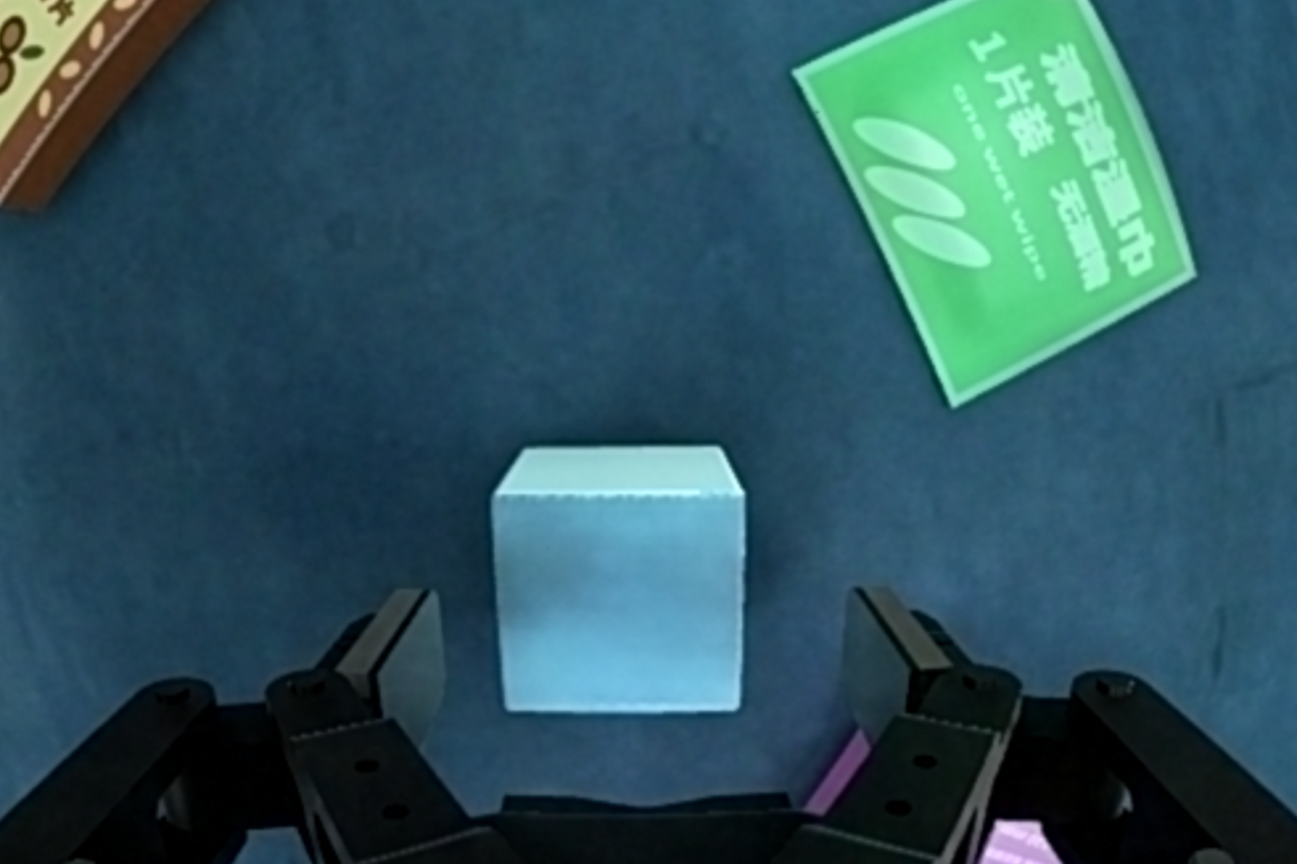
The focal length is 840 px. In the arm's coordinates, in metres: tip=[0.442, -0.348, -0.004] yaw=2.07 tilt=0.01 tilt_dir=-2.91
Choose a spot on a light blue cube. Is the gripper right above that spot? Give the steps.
Light blue cube: at (632, 587)
Spot straight below the gripper: (642, 605)
Gap right in the image ≈ -0.001 m
Gap up in the image ≈ 0.004 m
Image right, in the arm's axes = (cos(yaw), sin(yaw)) = (cos(2.07), sin(2.07)) = (-0.479, 0.878)
Image up, in the arm's axes = (-sin(yaw), cos(yaw)) = (-0.878, -0.479)
Move = gap right × image right + gap up × image up = -0.001 × (-0.479, 0.878) + 0.004 × (-0.878, -0.479) = (-0.003, -0.003) m
Goal = tip + move = (0.442, -0.348) + (-0.003, -0.003) = (0.439, -0.351) m
Distance to move = √((-0.003)² + (-0.003)²) = 0.004 m
Lined up (within 0.02 m)? 0.004 < 0.02, so yes
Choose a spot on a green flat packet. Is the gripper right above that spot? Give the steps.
Green flat packet: at (1034, 180)
Spot straight below the gripper: (642, 605)
Gap right in the image ≈ 0.103 m
Gap up in the image ≈ 0.092 m
Image right, in the arm's axes = (cos(yaw), sin(yaw)) = (cos(2.07), sin(2.07)) = (-0.479, 0.878)
Image up, in the arm's axes = (-sin(yaw), cos(yaw)) = (-0.878, -0.479)
Move = gap right × image right + gap up × image up = 0.103 × (-0.479, 0.878) + 0.092 × (-0.878, -0.479) = (-0.130, 0.046) m
Goal = tip + move = (0.442, -0.348) + (-0.130, 0.046) = (0.312, -0.302) m
Distance to move = √((-0.130)² + 0.046²) = 0.138 m
Lined up (within 0.02 m)? 0.138 ≥ 0.02, so no
